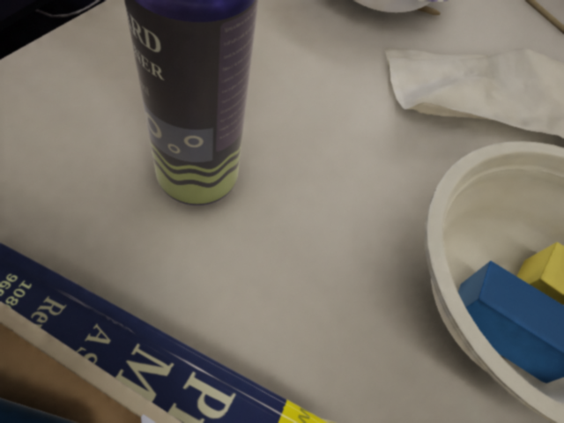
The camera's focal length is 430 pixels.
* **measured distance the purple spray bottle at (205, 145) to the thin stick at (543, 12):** 39.8 cm
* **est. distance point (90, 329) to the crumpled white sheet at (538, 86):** 35.6 cm
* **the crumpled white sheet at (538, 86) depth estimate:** 33.7 cm
